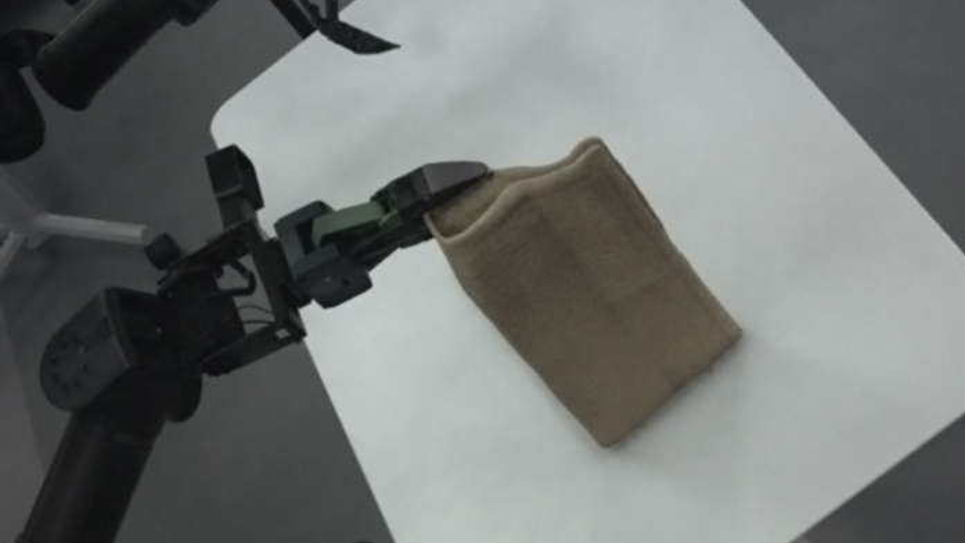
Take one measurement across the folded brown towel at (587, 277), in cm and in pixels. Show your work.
Physical size ≈ 16.4 cm
Endpoints: (505, 340), (661, 222)
Size in the image = √((661 - 505)² + (340 - 222)²) = 196 px
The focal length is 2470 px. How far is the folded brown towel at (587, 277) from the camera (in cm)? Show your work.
Distance from the camera = focal length × physical size / size in the image = 2470 × 16.4 / 196 = 206.7 cm
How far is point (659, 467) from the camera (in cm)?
224.6
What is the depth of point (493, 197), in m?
1.984
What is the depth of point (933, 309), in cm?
217.8
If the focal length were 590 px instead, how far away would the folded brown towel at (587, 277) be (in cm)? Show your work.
Distance from the camera = focal length × physical size / size in the image = 590 × 16.4 / 196 = 49.4 cm
